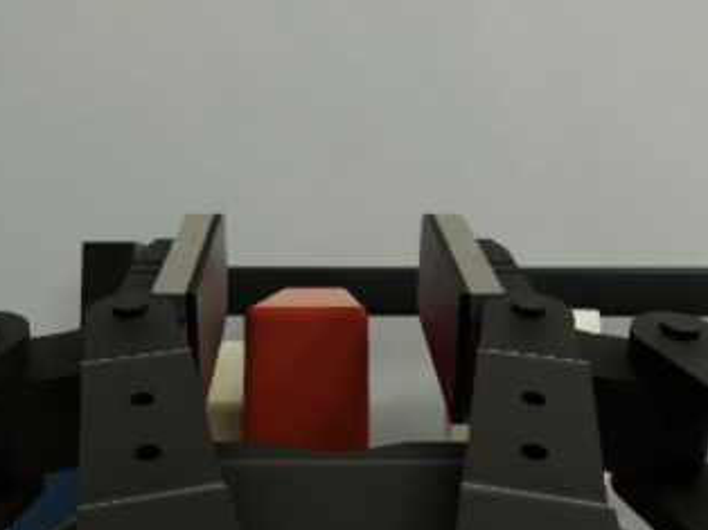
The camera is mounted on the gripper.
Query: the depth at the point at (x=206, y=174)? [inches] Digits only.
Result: 15.3
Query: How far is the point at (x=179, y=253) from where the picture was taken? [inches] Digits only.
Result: 5.3
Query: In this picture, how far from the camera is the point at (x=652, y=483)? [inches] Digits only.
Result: 4.6
